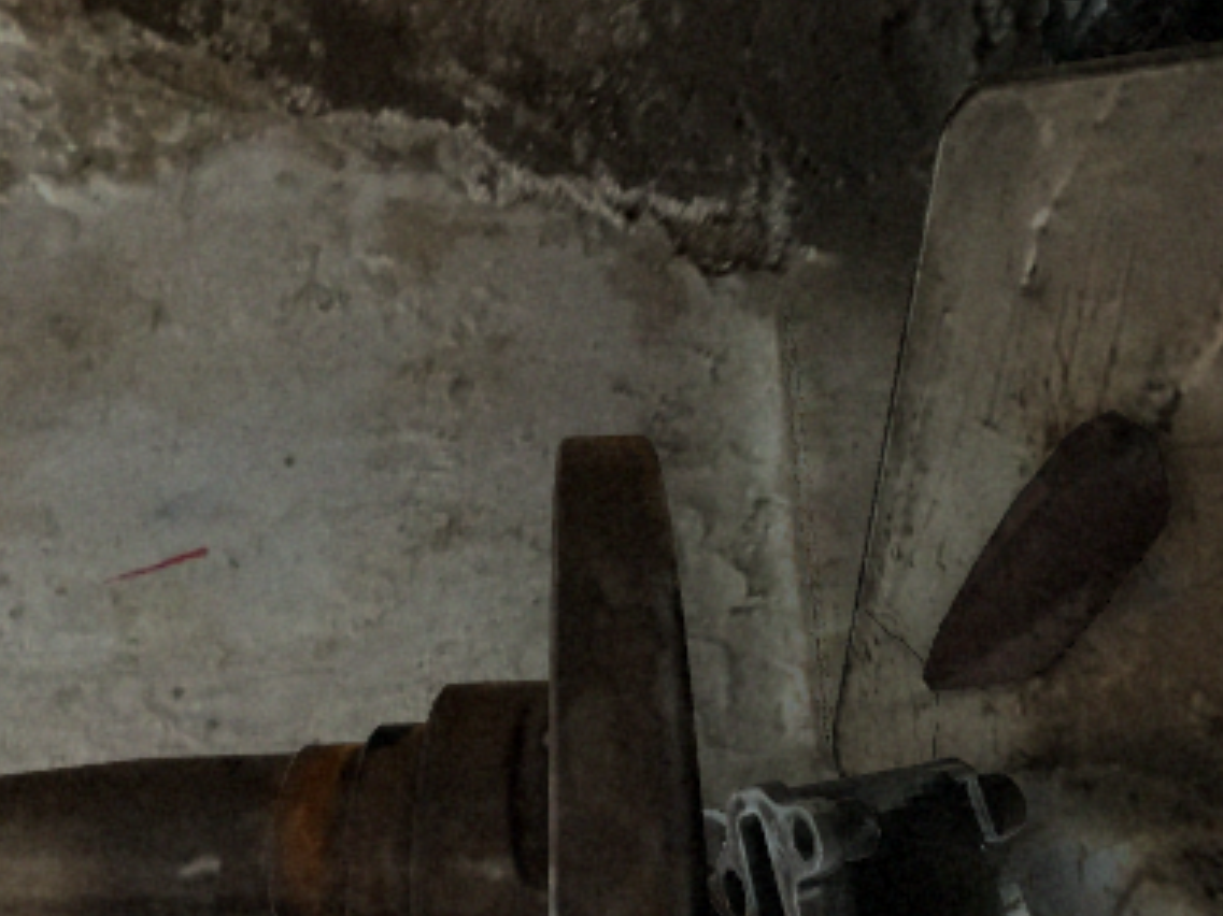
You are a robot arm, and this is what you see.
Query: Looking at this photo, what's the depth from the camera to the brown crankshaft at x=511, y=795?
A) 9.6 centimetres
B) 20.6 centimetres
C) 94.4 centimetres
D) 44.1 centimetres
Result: A
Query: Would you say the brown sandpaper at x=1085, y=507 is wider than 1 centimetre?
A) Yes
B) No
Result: A
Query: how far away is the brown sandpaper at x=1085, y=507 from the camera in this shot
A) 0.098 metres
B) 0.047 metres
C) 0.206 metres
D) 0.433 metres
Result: C
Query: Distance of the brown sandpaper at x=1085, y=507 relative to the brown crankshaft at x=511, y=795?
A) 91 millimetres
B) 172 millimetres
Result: B
